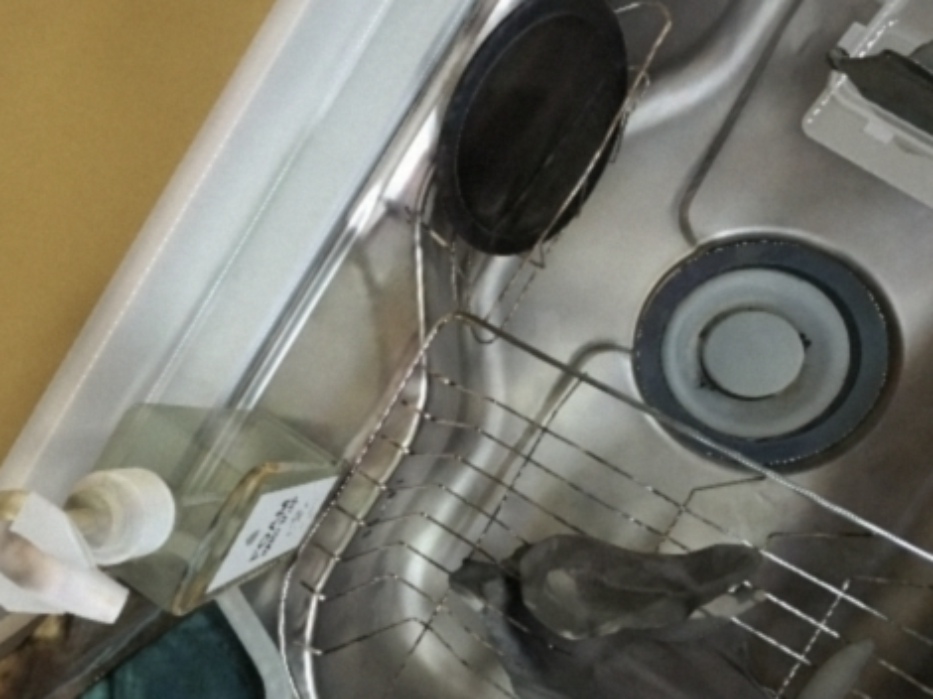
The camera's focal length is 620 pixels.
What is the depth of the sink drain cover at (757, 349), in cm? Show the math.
Physical size ≈ 14.6 cm
Edges: (690, 417), (818, 290)
Size in the image = sqrt((818 - 690)^2 + (417 - 290)^2) = 180 px
Distance from the camera = focal length * physical size / size in the image = 620 * 14.6 / 180 = 50.3 cm
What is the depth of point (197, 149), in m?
0.32
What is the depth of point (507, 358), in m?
0.54
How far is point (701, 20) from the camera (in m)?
0.47
